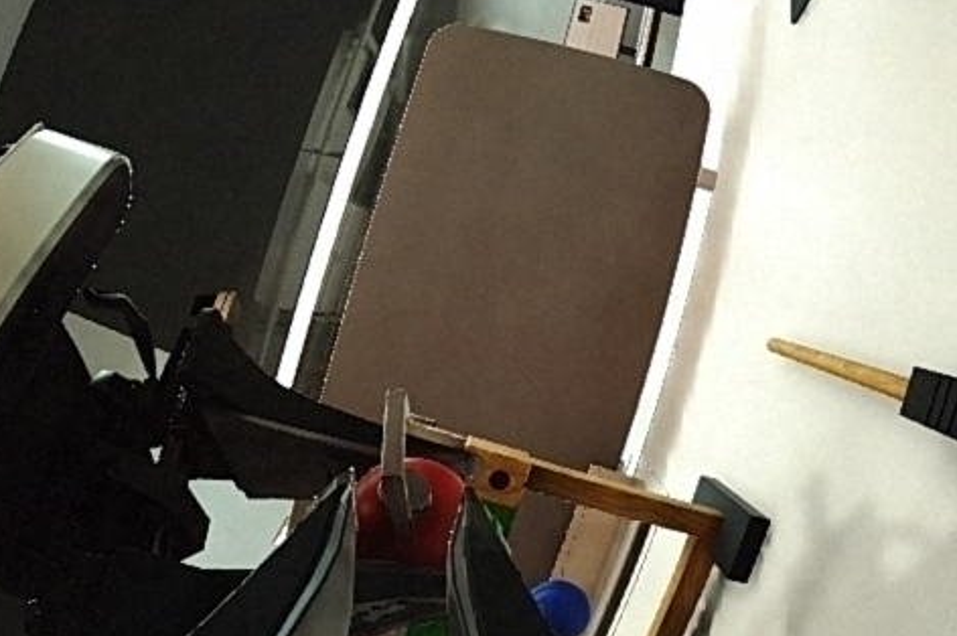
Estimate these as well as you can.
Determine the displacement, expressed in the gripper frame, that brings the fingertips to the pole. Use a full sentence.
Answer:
The displacement from the fingertips to the pole in the end-effector frame is 15 cm right, 0 cm up and 3 cm forward.
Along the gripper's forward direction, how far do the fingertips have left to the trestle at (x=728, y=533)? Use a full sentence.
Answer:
The gripper's remaining advance to be level with the trestle at (x=728, y=533) is 11 cm.
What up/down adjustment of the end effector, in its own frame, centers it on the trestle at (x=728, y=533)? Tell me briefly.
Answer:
It's 14 cm down in the gripper's frame.
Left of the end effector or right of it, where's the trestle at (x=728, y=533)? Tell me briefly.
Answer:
The trestle at (x=728, y=533) lies to the gripper's right.
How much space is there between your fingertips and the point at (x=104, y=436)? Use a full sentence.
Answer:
Measured from the fingertips, the point at (x=104, y=436) is 9 cm away.
